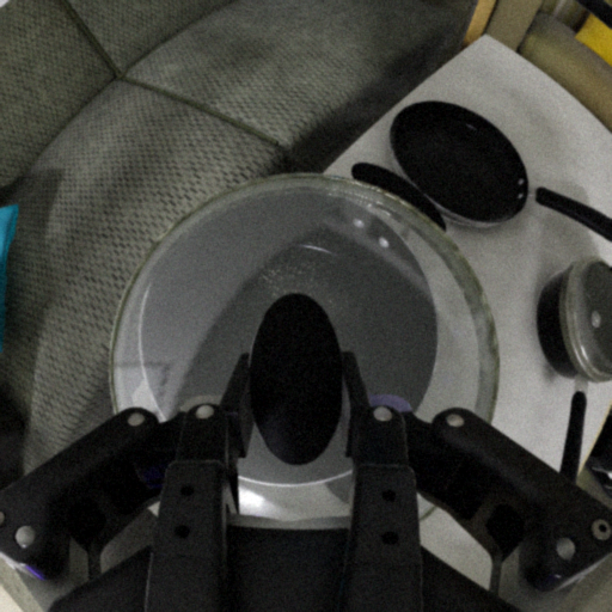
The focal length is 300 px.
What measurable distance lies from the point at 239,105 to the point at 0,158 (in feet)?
1.791

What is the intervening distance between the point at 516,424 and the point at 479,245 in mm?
225

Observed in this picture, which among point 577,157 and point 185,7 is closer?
point 577,157

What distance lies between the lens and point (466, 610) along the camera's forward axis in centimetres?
2.5

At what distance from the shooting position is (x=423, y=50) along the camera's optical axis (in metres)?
0.526

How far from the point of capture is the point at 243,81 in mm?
443

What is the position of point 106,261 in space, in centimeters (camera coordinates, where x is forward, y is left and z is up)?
(37.6, 29.1, 6.6)

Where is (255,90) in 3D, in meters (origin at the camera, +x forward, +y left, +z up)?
(0.437, 0.089, 0.380)

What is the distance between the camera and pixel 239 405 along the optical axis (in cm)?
8.4

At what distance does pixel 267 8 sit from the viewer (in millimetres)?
511

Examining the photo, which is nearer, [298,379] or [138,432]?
[138,432]

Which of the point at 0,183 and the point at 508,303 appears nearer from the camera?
the point at 508,303

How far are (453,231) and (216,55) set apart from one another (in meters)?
0.581

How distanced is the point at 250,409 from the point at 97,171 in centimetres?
53.8

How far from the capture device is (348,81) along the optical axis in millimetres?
442

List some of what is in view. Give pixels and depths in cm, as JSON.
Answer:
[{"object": "small black saucepan", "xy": [551, 318], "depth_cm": 26.6}, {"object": "black frying pan", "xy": [477, 163], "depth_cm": 35.1}]

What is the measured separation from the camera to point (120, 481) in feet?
0.215

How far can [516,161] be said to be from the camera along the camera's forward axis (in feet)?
1.068
